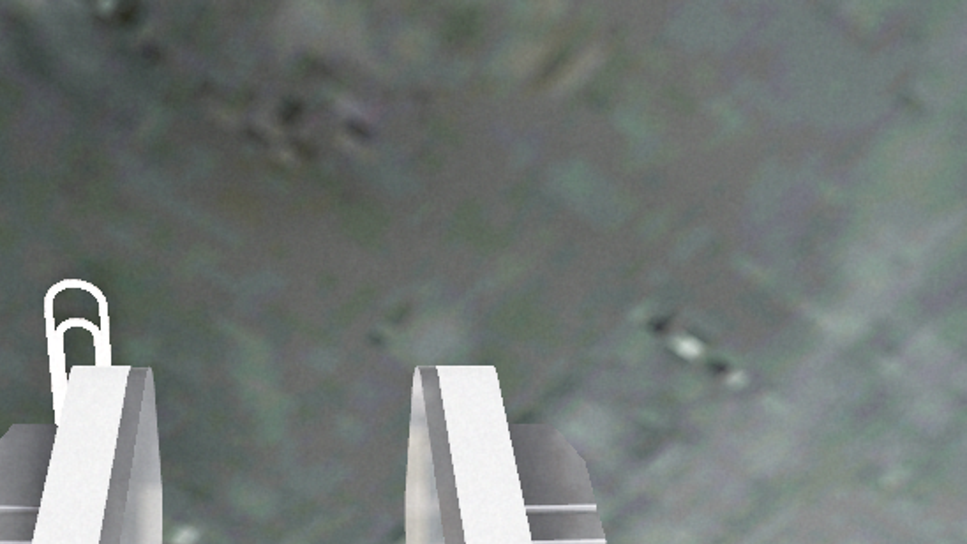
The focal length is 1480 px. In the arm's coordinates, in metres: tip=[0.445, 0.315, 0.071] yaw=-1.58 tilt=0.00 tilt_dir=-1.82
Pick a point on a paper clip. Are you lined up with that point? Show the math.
Paper clip: pixel (57, 336)
Going straight down, the gripper lands at: (284, 184)
Gap right in the image ≈ -0.029 m
Gap up in the image ≈ -0.021 m
Image right, in the arm's axes = (cos(yaw), sin(yaw)) = (cos(-1.58), sin(-1.58)) = (-0.009, -1.000)
Image up, in the arm's axes = (-sin(yaw), cos(yaw)) = (1.000, -0.009)
Move = gap right × image right + gap up × image up = -0.029 × (-0.009, -1.000) + (-0.021) × (1.000, -0.009) = (-0.021, 0.029) m
New position = tip + move = (0.445, 0.315) + (-0.021, 0.029) = (0.424, 0.344) m
Length of the move = √((-0.021)² + 0.029²) = 0.036 m
Lined up (within 0.02 m)? 0.036 ≥ 0.02, so no
